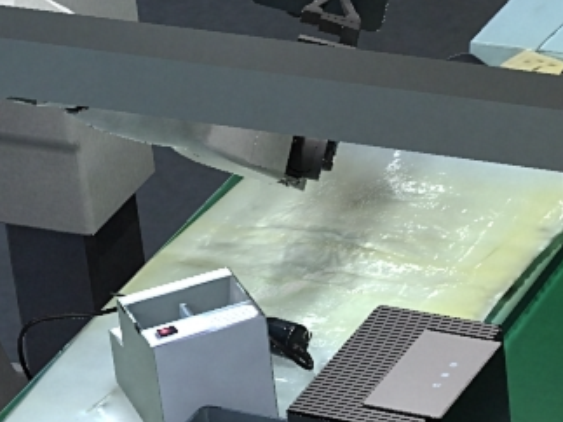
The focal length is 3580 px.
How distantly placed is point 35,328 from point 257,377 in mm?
617

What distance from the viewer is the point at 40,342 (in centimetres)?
430.2

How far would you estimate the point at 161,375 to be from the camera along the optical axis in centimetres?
369.7

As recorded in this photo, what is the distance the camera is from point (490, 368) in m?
3.257

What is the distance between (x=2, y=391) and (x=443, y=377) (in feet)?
4.339

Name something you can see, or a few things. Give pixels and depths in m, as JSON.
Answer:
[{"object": "grey screw feeder", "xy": [215, 328], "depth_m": 3.700}]

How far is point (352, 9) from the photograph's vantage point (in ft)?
13.218

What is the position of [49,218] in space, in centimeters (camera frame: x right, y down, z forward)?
(-27.0, 0.9, 417.1)

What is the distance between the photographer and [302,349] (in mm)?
3877

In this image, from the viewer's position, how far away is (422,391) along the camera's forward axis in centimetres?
321.3

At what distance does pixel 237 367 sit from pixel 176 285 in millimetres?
123

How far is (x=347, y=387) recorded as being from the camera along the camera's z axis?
127.35 inches

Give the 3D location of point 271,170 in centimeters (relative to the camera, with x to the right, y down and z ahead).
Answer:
(-1.1, -4.4, 387.0)

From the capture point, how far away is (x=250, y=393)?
12.288ft
